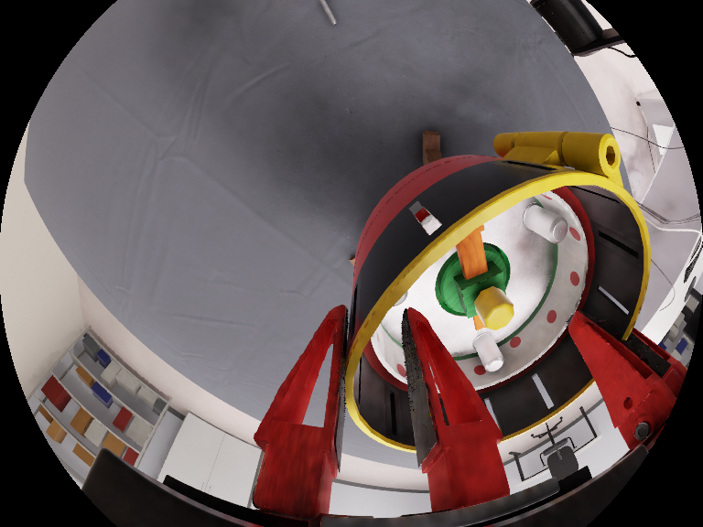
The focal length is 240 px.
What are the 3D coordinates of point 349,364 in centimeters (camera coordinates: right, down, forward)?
(-0.1, 2.8, 6.4)

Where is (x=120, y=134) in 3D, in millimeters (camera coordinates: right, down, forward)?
(-334, -186, 200)

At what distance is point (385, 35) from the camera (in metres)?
0.164

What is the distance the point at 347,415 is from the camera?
1.408 ft

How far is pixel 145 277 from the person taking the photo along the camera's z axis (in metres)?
0.304

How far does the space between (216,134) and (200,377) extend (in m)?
0.466

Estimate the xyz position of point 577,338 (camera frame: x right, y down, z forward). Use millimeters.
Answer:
(115, 38, 81)

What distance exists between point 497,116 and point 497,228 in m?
0.173

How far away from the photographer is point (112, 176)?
0.227 metres

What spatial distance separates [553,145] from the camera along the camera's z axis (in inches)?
2.07

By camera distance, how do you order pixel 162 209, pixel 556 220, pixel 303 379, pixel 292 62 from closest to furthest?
pixel 303 379, pixel 556 220, pixel 292 62, pixel 162 209

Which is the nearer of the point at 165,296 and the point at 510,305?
the point at 510,305

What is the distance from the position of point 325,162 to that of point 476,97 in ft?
0.575

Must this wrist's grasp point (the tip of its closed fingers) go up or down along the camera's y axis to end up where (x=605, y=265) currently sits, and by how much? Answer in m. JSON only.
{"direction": "up", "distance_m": 0.025}

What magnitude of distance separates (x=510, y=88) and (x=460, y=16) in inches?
3.81

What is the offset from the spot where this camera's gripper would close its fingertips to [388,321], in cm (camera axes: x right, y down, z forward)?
(1.3, 1.0, 4.8)

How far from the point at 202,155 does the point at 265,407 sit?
484 millimetres

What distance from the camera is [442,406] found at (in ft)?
0.413

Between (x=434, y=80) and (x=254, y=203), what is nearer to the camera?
(x=434, y=80)

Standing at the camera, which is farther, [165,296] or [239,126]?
[165,296]

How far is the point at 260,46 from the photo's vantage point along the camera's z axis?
0.169 metres

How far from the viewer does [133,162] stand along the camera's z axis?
0.221 meters

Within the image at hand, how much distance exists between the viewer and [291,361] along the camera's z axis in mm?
358

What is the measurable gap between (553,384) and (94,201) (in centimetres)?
62.1

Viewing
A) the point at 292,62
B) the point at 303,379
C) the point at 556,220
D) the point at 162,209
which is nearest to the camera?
the point at 303,379

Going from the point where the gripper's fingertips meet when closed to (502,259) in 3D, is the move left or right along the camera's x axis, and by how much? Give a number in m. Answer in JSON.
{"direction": "right", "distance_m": 0.079}

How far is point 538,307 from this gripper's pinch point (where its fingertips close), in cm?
12.7
